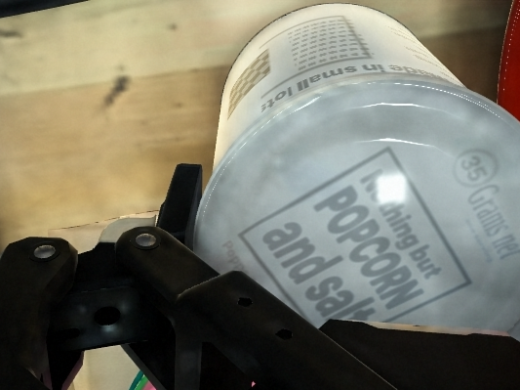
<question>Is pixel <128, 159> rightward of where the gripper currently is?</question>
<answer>no</answer>
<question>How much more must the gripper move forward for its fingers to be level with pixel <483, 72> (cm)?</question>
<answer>4</answer>
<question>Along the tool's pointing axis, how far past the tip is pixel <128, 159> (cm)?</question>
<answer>4</answer>
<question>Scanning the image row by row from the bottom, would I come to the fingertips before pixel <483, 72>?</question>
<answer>yes</answer>
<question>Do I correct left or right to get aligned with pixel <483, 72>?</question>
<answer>right</answer>
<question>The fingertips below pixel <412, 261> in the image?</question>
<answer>no</answer>
